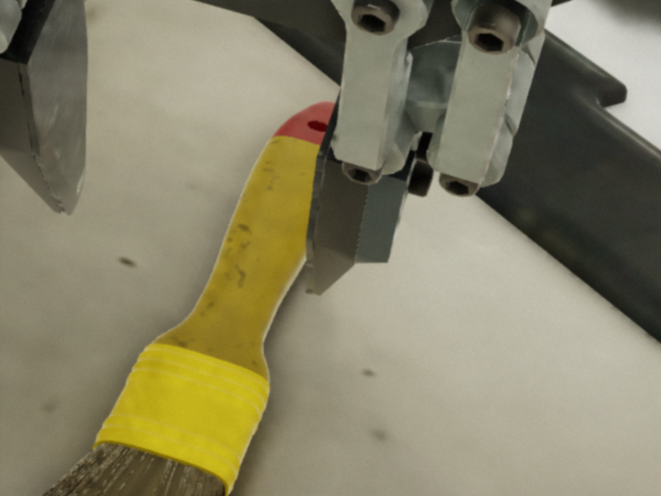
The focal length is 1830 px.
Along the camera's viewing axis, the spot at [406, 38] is 0.20 m out.
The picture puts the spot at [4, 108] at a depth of 0.26 m.
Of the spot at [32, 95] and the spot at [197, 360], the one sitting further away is the spot at [197, 360].
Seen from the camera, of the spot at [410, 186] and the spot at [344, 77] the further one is the spot at [410, 186].
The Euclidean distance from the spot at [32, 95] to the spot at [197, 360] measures 0.11 m.
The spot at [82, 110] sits 0.29 m from the camera.
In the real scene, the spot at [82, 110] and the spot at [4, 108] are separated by 0.03 m, point to point.
